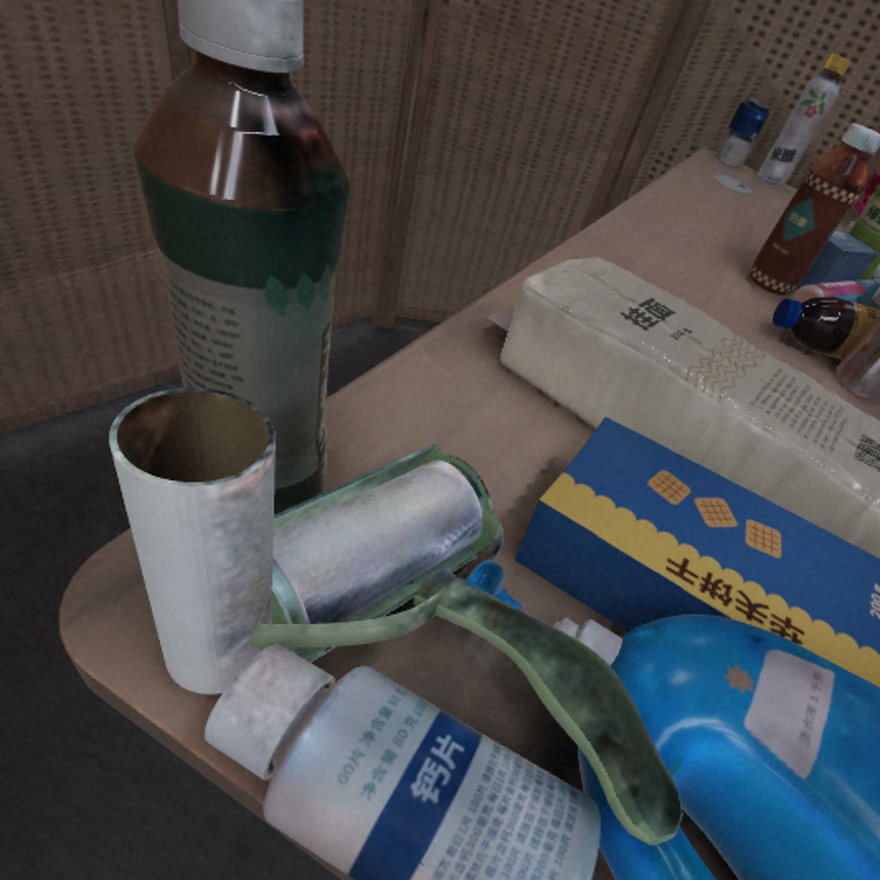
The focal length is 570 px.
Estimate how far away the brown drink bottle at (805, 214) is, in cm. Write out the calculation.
Actual size: about 6.1 cm
Opposite edges: (789, 203), (833, 233)
Size in the image = sqrt((833 - 789)^2 + (233 - 203)^2) = 53 px
Depth = focal length * actual size / size in the image = 570 * 6.1 / 53 = 65.6 cm
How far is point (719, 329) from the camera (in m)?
0.424
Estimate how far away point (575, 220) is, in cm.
146.2
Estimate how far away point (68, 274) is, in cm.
97.7
